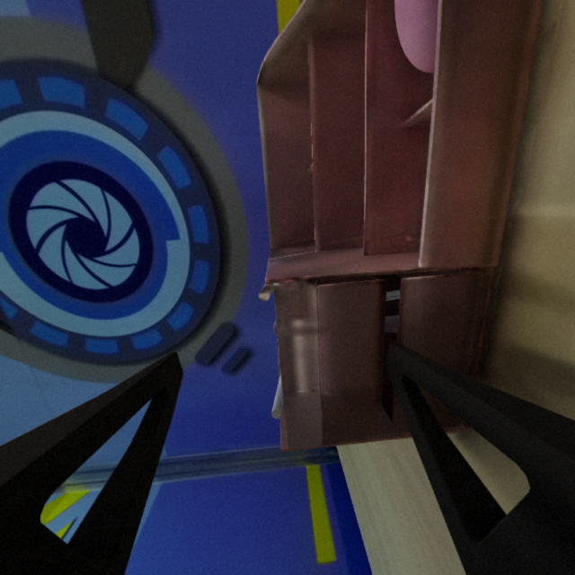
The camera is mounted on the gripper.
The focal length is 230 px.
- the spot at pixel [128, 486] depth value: 7.6 cm
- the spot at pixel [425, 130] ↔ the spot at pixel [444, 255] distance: 8.8 cm
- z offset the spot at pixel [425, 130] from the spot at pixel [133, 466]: 6.1 cm
